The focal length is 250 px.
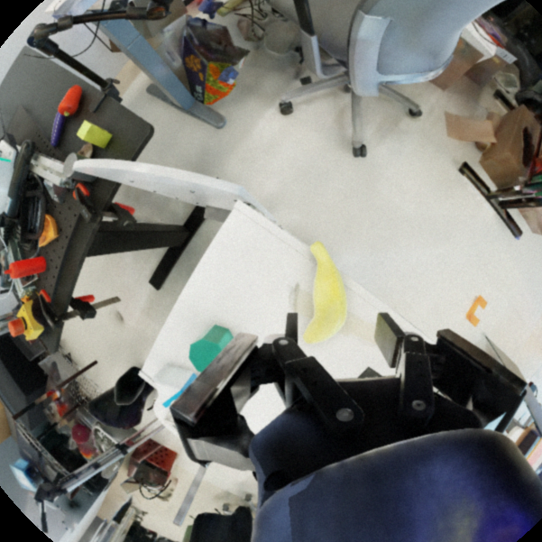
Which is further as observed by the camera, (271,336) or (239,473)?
(239,473)

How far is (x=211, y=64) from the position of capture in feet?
2.125

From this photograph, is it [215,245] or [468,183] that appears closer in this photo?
[215,245]

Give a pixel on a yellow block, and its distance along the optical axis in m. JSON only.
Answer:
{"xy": [88, 128], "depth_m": 0.290}

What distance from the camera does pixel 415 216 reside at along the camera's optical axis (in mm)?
974

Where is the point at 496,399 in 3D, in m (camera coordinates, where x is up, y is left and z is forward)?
(-0.050, -0.085, 0.057)

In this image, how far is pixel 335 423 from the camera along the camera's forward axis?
62 millimetres

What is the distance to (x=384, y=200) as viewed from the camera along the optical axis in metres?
0.981

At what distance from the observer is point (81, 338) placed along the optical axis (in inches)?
50.11

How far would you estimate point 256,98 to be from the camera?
974 millimetres

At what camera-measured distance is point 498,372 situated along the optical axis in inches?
2.61

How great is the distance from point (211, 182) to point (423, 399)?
217mm

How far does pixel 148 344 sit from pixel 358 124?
4.838 ft

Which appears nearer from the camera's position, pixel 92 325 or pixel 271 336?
pixel 271 336

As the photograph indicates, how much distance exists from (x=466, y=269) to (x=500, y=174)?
540 mm

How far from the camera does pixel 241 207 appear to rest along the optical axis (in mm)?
233

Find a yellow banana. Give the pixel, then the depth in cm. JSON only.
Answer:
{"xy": [335, 312], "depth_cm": 20.7}

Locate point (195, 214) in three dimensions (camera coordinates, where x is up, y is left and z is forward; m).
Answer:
(0.245, 0.331, 1.024)

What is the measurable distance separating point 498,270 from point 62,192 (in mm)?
1761
